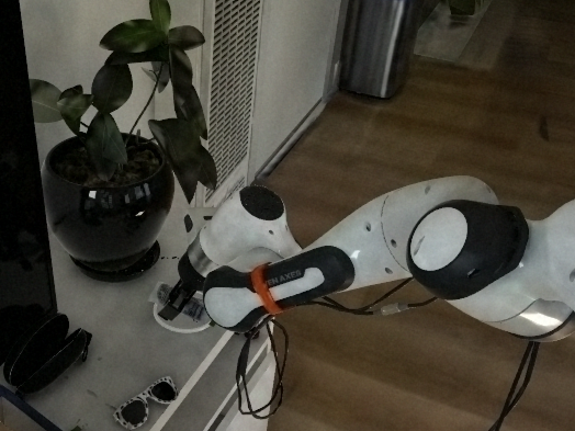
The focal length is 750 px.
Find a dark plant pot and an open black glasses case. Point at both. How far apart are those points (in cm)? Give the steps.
Dark plant pot: at (108, 219), depth ≈ 131.0 cm
Open black glasses case: at (24, 367), depth ≈ 123.1 cm
Gap across the image ≈ 28.0 cm
Depth gap = 131.0 - 123.1 = 7.9 cm
Total distance = √(gap across the image² + depth gap²) = √(28.0² + 7.9²) = 29.1 cm
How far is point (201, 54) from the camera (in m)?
1.845
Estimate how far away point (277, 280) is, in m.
0.980
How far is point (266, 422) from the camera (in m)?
1.746
